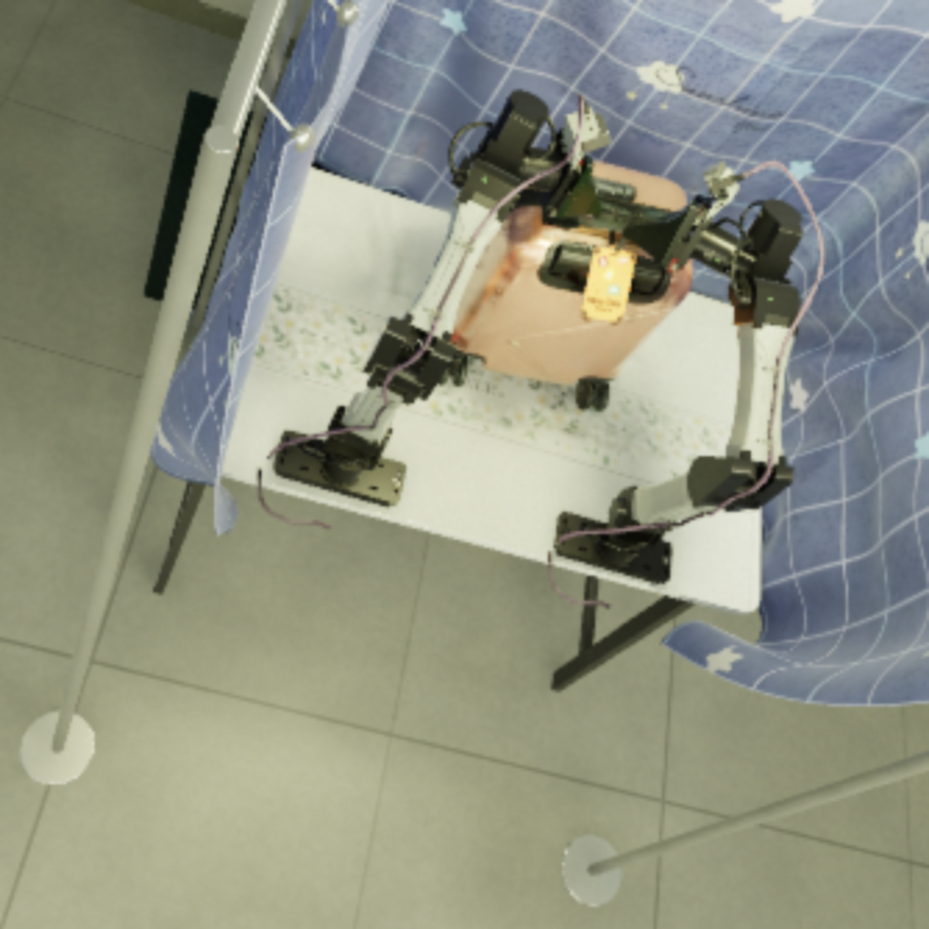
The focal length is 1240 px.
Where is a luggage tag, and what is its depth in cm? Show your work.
Location: (613, 257)
Endpoints: (600, 319), (616, 245)
Size in pixels = √((616 - 600)² + (319 - 245)²) = 76 px
Physical size ≈ 11.0 cm
Depth = focal length × physical size / size in pixels = 1240 × 11.0 / 76 = 179.5 cm
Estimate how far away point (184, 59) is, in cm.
315.8
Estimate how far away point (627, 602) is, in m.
2.808
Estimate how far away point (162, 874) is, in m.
2.215
